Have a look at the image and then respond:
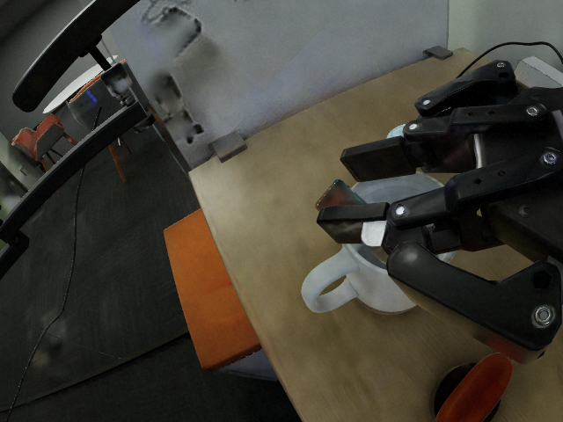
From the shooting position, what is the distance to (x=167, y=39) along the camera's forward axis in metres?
0.319

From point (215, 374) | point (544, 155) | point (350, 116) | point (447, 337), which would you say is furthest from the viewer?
point (215, 374)

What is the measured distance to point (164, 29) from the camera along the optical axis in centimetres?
30.7

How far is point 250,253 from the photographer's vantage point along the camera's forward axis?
0.321 m

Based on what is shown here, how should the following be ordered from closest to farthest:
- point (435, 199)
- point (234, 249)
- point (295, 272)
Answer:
point (435, 199), point (295, 272), point (234, 249)

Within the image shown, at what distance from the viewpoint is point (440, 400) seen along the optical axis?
0.532 feet

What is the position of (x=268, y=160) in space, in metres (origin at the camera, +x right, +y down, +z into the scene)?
(-0.019, -0.076, 0.411)

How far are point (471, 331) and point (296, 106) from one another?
1.644ft

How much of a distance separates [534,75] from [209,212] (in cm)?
67.7

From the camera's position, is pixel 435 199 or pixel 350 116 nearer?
pixel 435 199

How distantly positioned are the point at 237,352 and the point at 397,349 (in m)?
0.336

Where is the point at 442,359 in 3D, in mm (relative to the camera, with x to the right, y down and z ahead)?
(148, 136, 197)

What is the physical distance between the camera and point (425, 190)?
0.634 feet

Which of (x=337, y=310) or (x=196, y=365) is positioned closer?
(x=337, y=310)

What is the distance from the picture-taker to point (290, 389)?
0.718 ft

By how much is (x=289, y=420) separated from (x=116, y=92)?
1.043 m

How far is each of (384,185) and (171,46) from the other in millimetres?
350

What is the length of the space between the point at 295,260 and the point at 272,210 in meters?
0.080

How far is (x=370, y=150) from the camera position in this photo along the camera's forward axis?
5.13 inches

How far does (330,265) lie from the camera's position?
175 mm

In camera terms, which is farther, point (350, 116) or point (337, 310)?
point (350, 116)

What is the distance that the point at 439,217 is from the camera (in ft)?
0.268

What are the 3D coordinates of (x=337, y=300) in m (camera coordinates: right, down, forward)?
(0.047, 0.075, 0.221)
